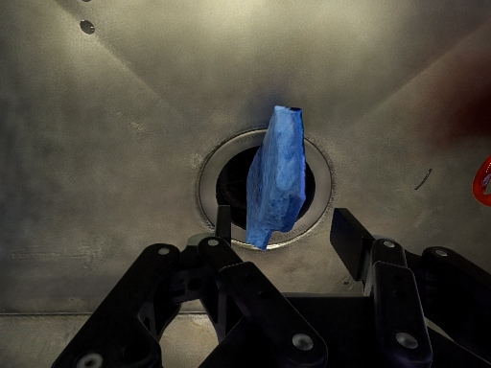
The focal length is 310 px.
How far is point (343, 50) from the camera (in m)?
0.213
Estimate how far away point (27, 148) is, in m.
0.233
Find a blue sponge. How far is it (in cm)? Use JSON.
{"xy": [275, 188], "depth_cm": 17.0}
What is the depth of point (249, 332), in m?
0.083
